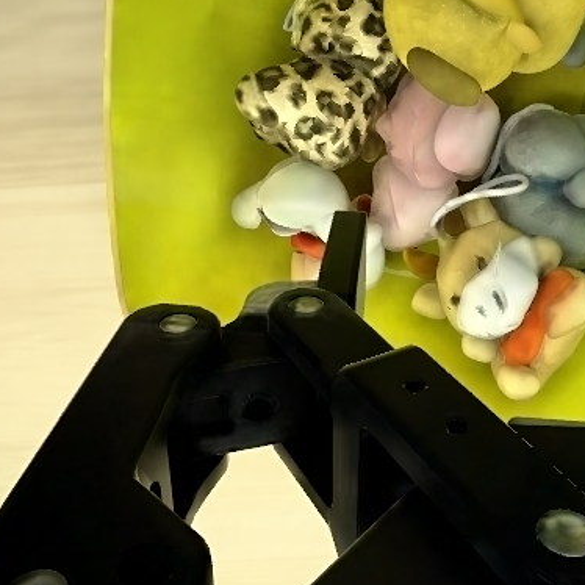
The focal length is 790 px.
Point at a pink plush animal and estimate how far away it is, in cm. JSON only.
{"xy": [423, 157], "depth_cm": 26.6}
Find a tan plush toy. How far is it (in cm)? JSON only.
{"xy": [527, 288], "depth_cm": 25.6}
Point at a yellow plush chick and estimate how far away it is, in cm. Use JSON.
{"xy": [532, 8], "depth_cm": 24.1}
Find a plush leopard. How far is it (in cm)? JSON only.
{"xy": [344, 94], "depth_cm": 25.3}
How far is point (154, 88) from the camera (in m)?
0.237
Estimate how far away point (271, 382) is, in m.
0.118
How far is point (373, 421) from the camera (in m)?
0.094
